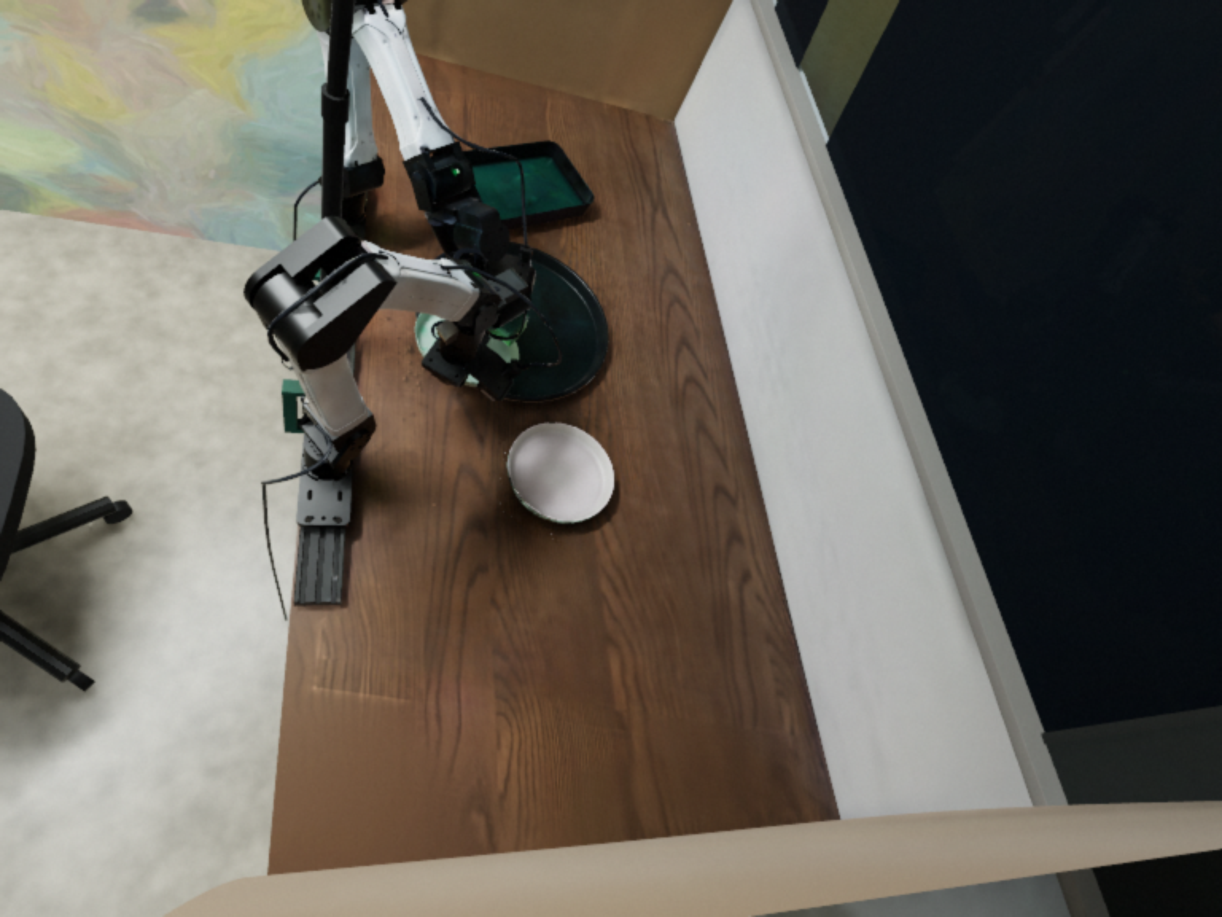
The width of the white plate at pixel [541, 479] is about eighteen centimetres.
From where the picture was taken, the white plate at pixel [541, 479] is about one hundred fifteen centimetres away.
